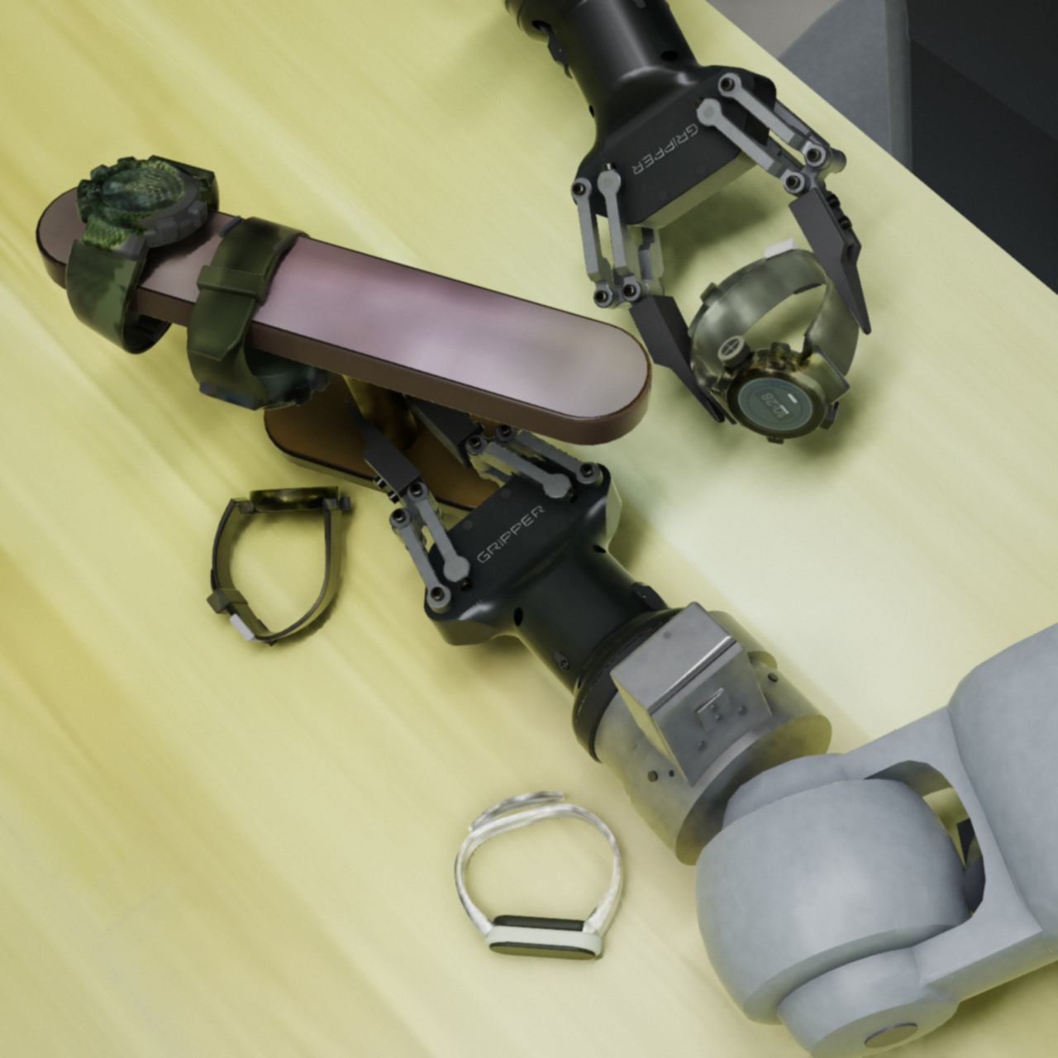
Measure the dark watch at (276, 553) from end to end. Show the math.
True span ≈ 6.7 cm
Edge pixels: (263, 642), (287, 488)
Span in pixels = √((287 − 263)² + (642 − 488)²) = 156 px
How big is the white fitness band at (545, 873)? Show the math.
True span ≈ 6.8 cm
Edge pixels: (454, 867), (622, 879)
Span in pixels = √((622 − 454)² + (879 − 867)²) = 168 px
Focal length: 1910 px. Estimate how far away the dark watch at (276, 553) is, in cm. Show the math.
Depth = focal length × true span ÷ span in pixels = 1910 × 6.7 ÷ 156 = 82.0 cm
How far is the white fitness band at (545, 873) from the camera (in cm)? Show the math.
Depth = focal length × true span ÷ span in pixels = 1910 × 6.8 ÷ 168 = 77.3 cm
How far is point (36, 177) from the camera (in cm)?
92.6
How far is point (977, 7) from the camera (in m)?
0.970
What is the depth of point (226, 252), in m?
0.721
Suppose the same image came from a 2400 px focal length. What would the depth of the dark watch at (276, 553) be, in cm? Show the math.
Depth = focal length × true span ÷ span in pixels = 2400 × 6.7 ÷ 156 = 103.1 cm
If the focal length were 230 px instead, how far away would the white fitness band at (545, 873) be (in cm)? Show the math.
Depth = focal length × true span ÷ span in pixels = 230 × 6.8 ÷ 168 = 9.3 cm
